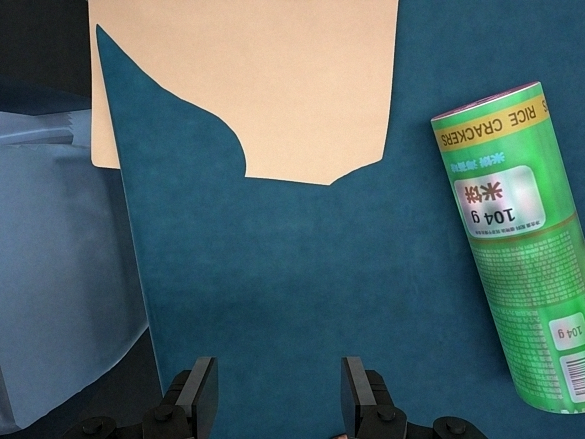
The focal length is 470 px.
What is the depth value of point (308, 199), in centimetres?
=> 33.0 centimetres
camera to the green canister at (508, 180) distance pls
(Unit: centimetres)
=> 26.6 centimetres
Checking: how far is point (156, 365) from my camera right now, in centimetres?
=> 77.7 centimetres
